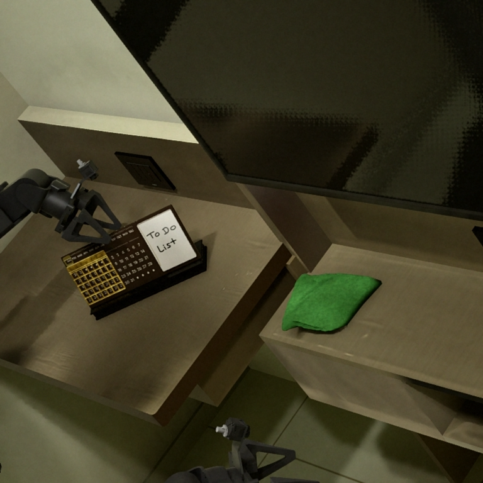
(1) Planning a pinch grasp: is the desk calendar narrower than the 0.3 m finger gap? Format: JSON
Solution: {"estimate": true}
